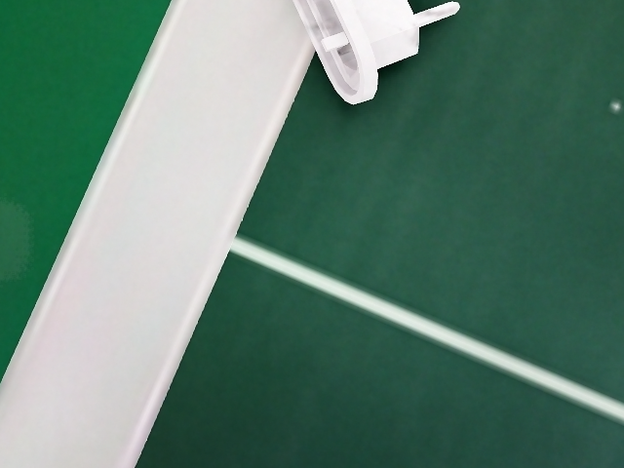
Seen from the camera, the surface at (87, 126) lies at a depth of 24.2 centimeters.
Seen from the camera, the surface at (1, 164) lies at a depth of 24.1 centimeters.
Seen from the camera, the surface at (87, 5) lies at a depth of 24.4 centimeters.
